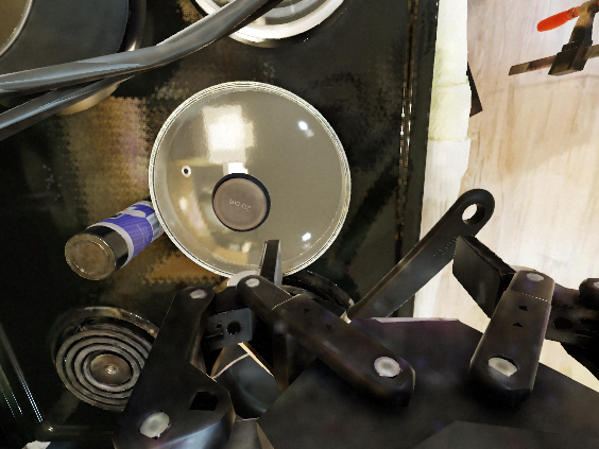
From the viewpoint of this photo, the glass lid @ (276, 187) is 12 inches away.
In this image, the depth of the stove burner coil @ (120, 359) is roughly 16 inches.
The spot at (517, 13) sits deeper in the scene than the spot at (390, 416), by 40 inches.
